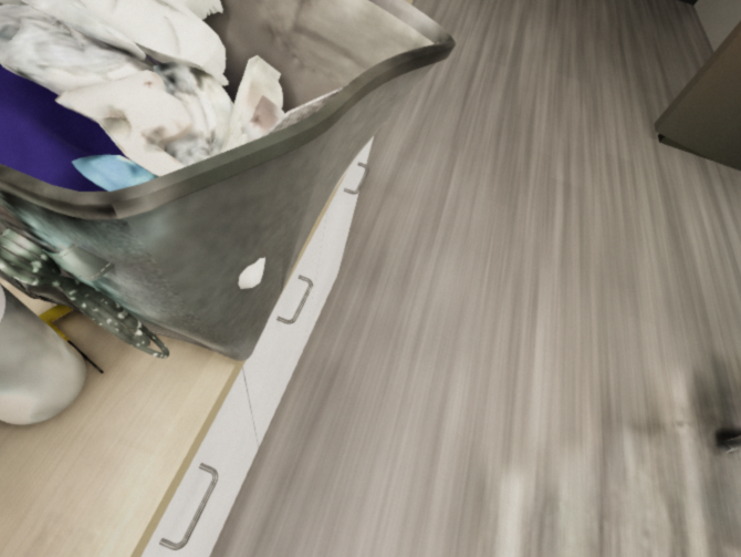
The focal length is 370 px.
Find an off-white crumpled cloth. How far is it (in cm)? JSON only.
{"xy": [157, 114], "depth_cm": 31.7}
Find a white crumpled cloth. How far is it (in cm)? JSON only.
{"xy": [79, 20], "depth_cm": 29.2}
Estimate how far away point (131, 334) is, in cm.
30.4
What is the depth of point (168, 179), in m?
0.196
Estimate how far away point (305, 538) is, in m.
1.147
